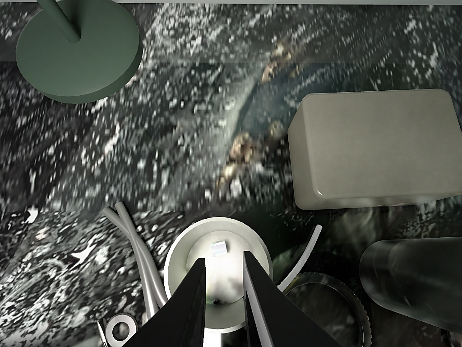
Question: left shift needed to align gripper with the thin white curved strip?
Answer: No.

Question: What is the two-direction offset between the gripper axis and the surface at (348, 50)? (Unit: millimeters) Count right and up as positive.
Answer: [121, 81]

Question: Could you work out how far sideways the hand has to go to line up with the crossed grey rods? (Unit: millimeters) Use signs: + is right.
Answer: -58

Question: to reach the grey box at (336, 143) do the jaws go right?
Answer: Yes.

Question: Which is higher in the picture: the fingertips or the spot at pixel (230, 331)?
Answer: The fingertips.

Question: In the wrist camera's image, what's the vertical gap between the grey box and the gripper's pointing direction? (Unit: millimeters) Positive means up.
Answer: 28

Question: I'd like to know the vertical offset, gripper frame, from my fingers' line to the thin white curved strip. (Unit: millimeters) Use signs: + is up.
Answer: -62

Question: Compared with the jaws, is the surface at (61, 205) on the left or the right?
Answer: left

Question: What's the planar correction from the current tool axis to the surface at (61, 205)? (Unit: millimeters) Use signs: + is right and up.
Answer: [-130, -30]

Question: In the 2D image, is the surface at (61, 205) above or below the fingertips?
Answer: Above.

